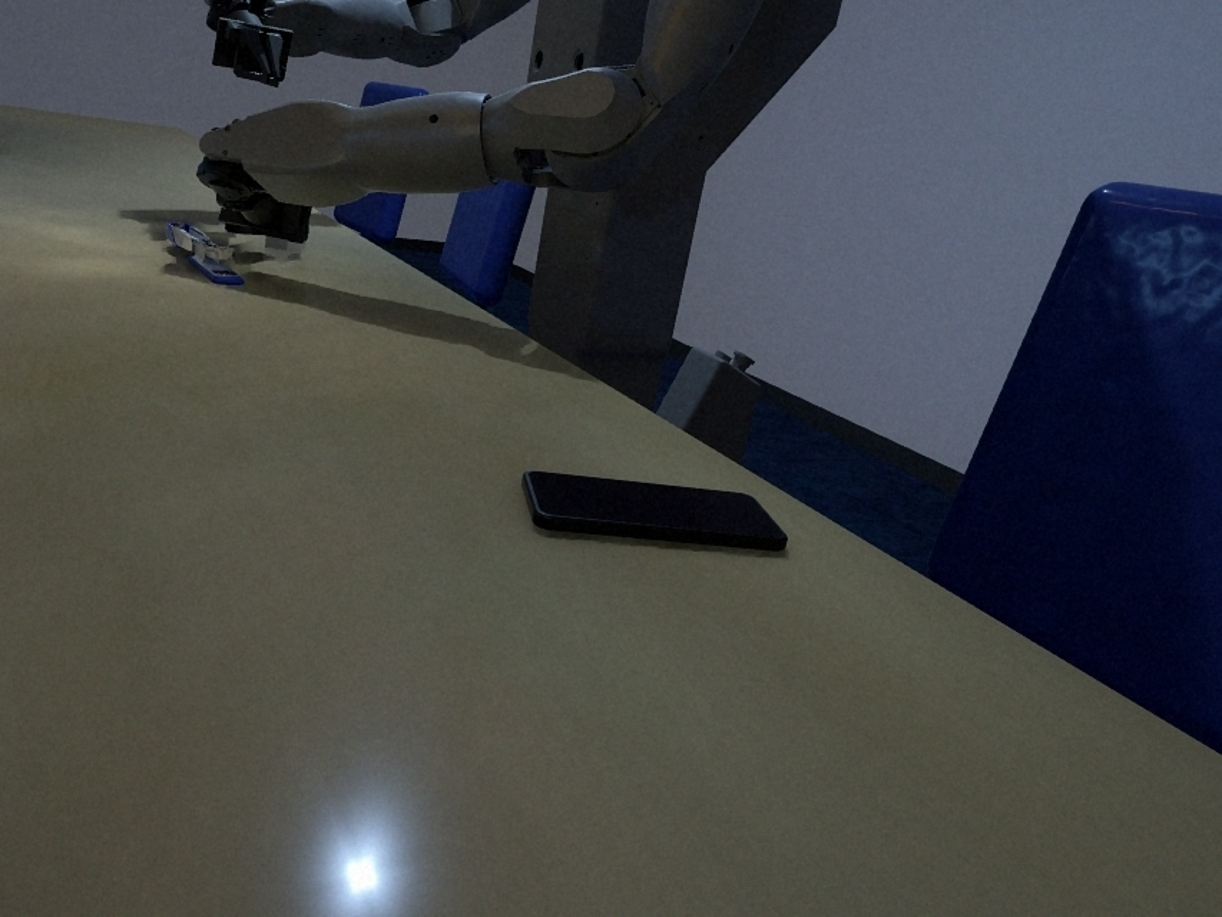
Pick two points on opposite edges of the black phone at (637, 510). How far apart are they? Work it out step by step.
Real span: about 15.6 cm
Endpoints: (524, 498), (777, 525)
Span in the image = sqrt((777 - 524)^2 + (525 - 498)^2) = 254 px
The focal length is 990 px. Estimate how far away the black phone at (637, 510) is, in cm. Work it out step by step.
Distance = focal length * real span / span in the image = 990 * 15.6 / 254 = 60.8 cm
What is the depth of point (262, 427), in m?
0.655
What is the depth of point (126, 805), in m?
0.307
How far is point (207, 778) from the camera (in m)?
0.325
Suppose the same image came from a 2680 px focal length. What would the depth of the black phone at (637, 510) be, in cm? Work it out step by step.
Distance = focal length * real span / span in the image = 2680 * 15.6 / 254 = 164.6 cm
